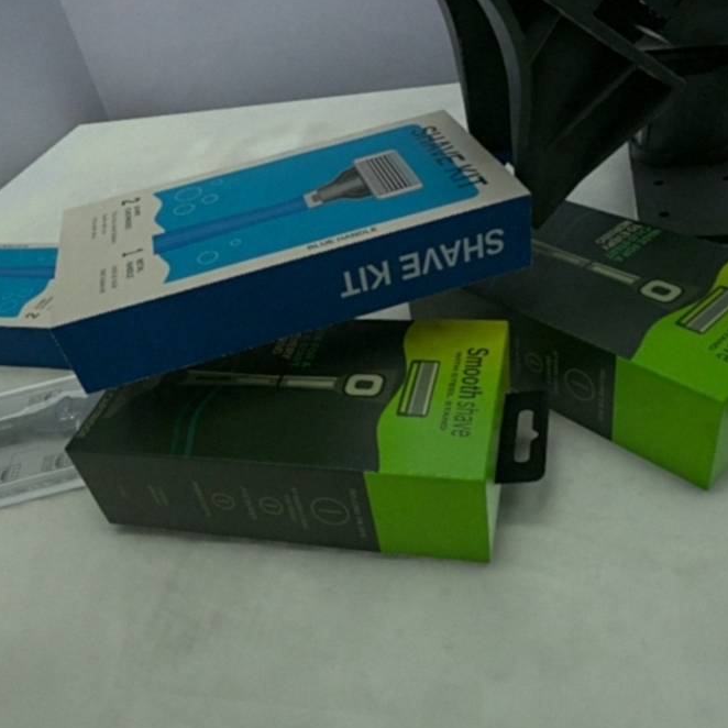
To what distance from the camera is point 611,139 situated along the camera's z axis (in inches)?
11.62

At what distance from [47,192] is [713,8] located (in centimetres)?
58.6

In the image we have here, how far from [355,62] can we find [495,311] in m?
0.56

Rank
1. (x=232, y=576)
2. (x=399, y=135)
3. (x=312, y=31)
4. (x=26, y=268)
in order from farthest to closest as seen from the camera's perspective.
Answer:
1. (x=312, y=31)
2. (x=26, y=268)
3. (x=399, y=135)
4. (x=232, y=576)

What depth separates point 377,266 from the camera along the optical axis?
11.28 inches

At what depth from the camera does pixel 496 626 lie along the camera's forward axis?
273mm

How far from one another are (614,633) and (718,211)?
27.4cm

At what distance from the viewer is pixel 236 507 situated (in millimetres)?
309

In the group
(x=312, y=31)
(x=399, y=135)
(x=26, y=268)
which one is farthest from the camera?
(x=312, y=31)

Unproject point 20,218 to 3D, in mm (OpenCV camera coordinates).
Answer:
(-316, -134, 671)

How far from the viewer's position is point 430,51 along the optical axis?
785mm

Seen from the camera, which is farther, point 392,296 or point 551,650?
point 392,296

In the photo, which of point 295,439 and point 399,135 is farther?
point 399,135

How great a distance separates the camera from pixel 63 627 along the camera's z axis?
1.013 ft

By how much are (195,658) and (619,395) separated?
0.21 m

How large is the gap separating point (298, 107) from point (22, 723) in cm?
64.1

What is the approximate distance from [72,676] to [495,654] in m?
0.17

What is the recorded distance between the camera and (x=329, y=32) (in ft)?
2.60

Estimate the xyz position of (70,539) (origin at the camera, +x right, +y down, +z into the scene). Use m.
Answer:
(-0.141, 0.085, 0.348)

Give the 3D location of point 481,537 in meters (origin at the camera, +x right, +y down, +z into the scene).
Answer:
(0.046, 0.068, 0.283)

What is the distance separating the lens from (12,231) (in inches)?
25.62

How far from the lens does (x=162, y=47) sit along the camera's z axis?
845 millimetres

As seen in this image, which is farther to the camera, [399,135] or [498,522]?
[399,135]
